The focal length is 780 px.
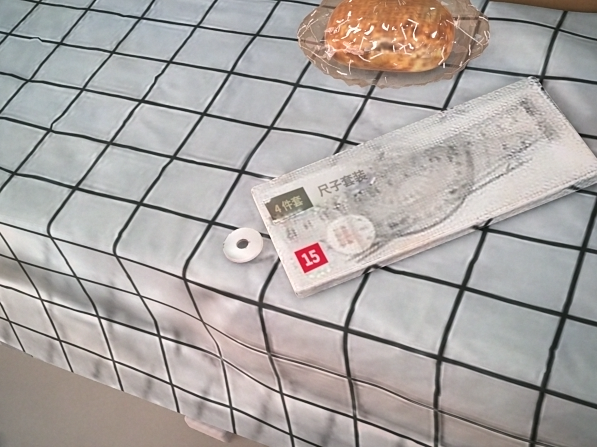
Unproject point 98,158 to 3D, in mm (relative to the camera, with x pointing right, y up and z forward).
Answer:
(-126, 41, 491)

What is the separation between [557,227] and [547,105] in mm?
79

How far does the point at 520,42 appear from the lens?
18.60 inches

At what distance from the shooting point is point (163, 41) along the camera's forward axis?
21.71 inches

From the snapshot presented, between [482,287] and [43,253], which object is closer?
[482,287]

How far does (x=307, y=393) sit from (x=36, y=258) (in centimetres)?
19.7

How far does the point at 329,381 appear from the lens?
0.425 m

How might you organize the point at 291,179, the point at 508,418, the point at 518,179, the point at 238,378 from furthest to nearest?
the point at 238,378
the point at 291,179
the point at 518,179
the point at 508,418

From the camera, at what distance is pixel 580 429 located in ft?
1.162

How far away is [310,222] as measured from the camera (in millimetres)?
414

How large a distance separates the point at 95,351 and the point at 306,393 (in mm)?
182

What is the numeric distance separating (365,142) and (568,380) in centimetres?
17.2

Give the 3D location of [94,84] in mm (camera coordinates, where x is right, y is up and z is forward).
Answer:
(-141, 96, 536)

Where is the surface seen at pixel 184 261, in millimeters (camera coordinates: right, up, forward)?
(-63, -21, 427)

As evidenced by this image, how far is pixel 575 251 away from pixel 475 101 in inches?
4.35

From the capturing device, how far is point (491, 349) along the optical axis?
36.2cm

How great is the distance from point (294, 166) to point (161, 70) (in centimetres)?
14.1

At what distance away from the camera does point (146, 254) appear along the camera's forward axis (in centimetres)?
43.7

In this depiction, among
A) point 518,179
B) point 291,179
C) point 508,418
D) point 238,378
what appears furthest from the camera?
point 238,378

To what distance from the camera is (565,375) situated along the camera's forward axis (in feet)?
1.139

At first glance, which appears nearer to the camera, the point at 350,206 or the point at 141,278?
the point at 350,206

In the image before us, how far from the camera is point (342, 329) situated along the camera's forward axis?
0.388m

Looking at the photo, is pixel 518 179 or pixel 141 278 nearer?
pixel 518 179
